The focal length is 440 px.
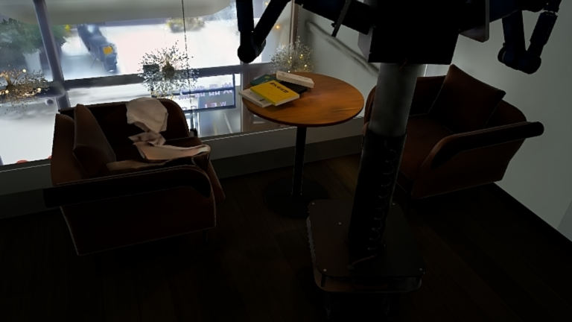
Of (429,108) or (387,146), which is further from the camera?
(429,108)

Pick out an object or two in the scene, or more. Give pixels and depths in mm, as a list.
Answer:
- white book (297, 78): 2550 mm
- beige cloth (146, 112): 2443 mm
- yellow book (279, 94): 2383 mm
- armchair (166, 214): 2145 mm

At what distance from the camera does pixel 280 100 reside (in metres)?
2.325

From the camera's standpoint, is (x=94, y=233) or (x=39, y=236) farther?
(x=39, y=236)

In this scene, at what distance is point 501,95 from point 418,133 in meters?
0.534

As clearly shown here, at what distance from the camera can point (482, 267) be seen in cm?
247.4

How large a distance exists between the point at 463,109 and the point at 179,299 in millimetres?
2052

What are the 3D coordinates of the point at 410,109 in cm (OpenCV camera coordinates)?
(88.6, -36.2, 310.9)

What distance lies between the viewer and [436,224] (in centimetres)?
276.2

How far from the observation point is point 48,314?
206.9 centimetres

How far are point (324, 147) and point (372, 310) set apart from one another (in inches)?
54.50

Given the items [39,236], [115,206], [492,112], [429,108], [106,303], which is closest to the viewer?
[115,206]

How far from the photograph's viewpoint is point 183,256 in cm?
242.8

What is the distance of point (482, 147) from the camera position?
247.3 cm

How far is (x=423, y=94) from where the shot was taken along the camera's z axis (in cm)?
309.8

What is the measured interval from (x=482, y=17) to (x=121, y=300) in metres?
1.999

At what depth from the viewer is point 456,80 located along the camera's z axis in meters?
2.892

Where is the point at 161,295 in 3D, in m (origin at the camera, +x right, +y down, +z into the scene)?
(-0.622, 0.674, 2.196)
